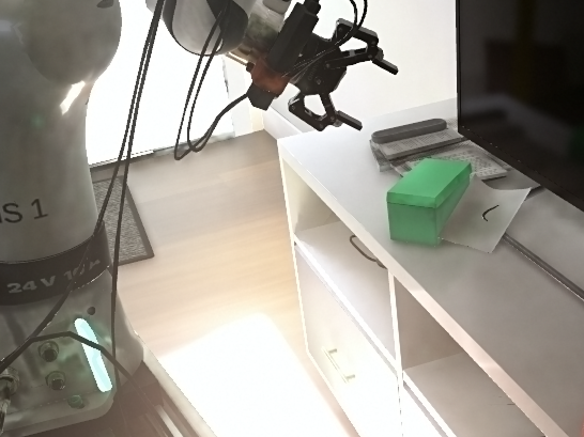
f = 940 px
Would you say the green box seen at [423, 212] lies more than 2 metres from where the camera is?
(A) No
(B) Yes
A
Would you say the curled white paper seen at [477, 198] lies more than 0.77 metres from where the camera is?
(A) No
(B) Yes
B
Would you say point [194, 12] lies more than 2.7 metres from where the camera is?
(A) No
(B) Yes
A
